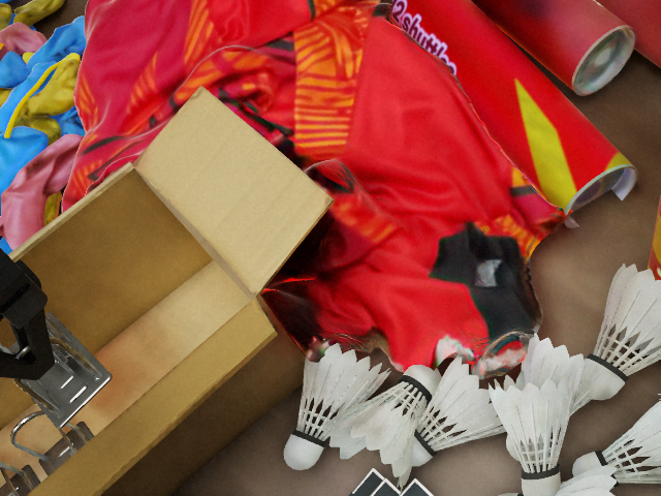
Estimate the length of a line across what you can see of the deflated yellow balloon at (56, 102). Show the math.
Real span ≈ 3.1 cm
Opposite edges: (41, 89), (65, 111)
Apparent span = √((65 − 41)² + (111 − 89)²) = 33 px
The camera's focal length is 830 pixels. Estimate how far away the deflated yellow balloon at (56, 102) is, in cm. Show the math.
Depth = focal length × real span / apparent span = 830 × 3.1 / 33 = 78.0 cm
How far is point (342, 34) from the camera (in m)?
0.627
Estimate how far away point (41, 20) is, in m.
0.879
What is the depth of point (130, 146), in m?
0.636
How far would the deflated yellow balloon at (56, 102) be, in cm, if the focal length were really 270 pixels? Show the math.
Depth = focal length × real span / apparent span = 270 × 3.1 / 33 = 25.4 cm
